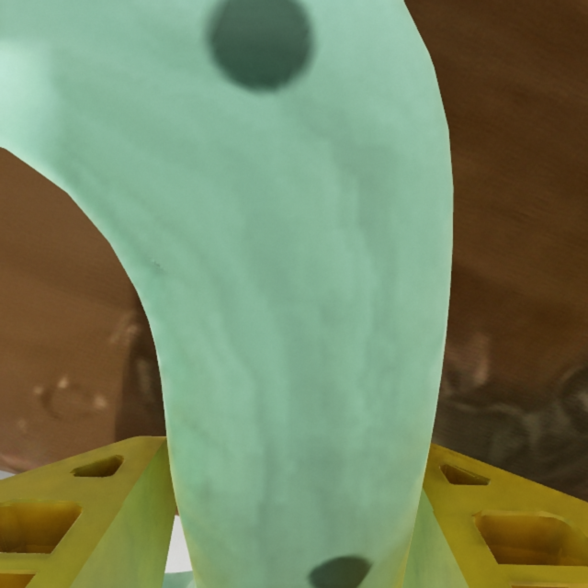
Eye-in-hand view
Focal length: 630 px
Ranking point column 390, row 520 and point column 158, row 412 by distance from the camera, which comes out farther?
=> Point column 158, row 412.
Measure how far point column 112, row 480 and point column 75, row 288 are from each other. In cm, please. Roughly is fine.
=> Around 14 cm.
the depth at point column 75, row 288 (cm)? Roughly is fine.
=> Around 21 cm.
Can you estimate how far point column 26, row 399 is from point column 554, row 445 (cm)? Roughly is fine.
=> Around 20 cm.
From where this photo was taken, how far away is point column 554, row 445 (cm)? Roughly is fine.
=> Around 24 cm.
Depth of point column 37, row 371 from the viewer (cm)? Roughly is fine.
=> Around 22 cm.
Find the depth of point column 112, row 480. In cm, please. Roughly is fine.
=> Around 8 cm.
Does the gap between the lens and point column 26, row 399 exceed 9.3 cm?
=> Yes.
